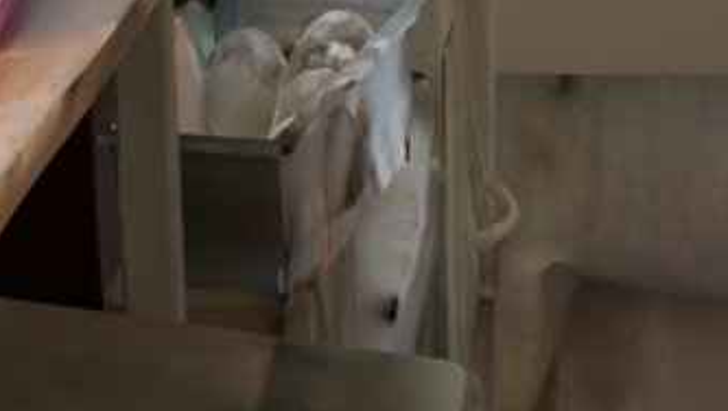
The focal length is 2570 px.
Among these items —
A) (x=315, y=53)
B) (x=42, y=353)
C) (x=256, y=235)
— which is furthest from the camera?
(x=315, y=53)

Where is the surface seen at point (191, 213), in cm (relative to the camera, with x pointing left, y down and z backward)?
(8.1, 0.4, -120.9)

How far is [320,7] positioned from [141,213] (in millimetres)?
300

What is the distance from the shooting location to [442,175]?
1543mm

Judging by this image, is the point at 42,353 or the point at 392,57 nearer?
the point at 42,353

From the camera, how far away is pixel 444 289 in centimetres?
156.7

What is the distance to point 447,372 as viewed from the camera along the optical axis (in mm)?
1147

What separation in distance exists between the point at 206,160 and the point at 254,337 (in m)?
0.091

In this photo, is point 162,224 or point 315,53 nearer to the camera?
point 162,224

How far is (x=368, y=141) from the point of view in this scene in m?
1.350

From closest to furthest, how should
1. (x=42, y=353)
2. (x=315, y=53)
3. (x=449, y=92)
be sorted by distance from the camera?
(x=42, y=353)
(x=315, y=53)
(x=449, y=92)

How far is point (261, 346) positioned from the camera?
114.9 cm

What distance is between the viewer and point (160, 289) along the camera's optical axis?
1177mm

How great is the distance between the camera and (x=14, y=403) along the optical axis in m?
1.078

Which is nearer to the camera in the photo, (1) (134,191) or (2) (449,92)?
(1) (134,191)

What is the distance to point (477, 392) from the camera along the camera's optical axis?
173.8cm

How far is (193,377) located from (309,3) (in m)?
0.371

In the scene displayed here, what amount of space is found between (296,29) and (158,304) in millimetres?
306

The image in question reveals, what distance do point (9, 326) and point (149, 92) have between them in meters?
0.121

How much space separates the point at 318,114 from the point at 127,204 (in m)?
0.111

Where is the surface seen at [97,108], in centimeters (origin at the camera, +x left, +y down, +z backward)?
(12.8, -4.7, -123.5)

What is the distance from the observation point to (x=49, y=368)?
1109 mm

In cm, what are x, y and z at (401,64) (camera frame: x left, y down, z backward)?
(-2.0, -7.7, -140.5)
